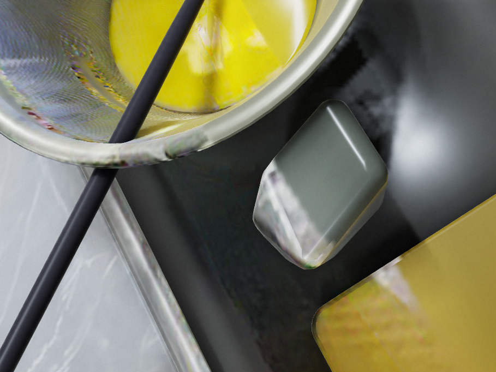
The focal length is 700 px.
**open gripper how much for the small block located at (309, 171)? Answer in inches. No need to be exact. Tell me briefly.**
Probably around 2 in.

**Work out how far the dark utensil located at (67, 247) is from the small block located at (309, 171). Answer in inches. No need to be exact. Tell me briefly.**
Best guess: 3 in.

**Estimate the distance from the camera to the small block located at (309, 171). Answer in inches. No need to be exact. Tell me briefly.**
Roughly 9 in.

